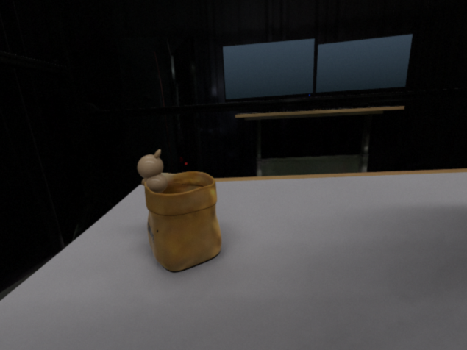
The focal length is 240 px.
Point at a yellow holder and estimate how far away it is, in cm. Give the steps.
Pixel: (186, 245)
Edges: (148, 214), (216, 203)
Apparent span = sqrt((216 - 148)^2 + (214 - 203)^2) = 69 px
True span: about 6.5 cm
Distance = focal length * true span / apparent span = 240 * 6.5 / 69 = 22.6 cm
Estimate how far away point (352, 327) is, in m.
0.15
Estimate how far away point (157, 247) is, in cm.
21.8
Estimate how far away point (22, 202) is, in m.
0.99
